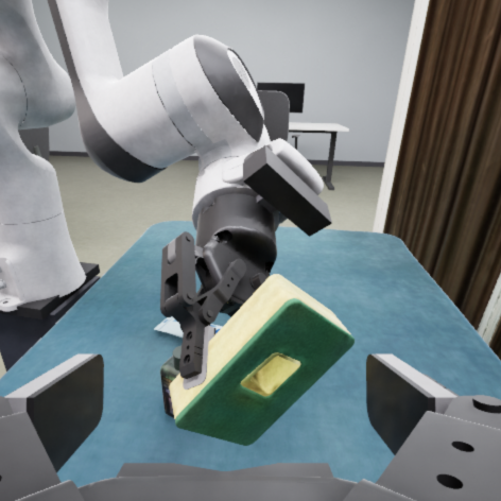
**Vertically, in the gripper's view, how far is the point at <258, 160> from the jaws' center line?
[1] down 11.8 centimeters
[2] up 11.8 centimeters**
[2] up 11.8 centimeters

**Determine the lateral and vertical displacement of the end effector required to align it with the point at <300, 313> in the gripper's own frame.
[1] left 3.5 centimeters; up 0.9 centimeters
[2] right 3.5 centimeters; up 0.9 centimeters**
[2] right 3.5 centimeters; up 0.9 centimeters

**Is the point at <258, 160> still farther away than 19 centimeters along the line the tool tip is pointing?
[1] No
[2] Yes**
[1] No

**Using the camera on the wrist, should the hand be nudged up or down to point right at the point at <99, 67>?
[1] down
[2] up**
[2] up

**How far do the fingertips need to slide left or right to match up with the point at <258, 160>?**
right 1.5 centimeters

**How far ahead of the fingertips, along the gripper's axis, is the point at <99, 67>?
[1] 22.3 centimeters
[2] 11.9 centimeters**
[1] 22.3 centimeters

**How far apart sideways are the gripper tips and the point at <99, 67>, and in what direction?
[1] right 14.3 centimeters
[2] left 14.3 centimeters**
[2] left 14.3 centimeters

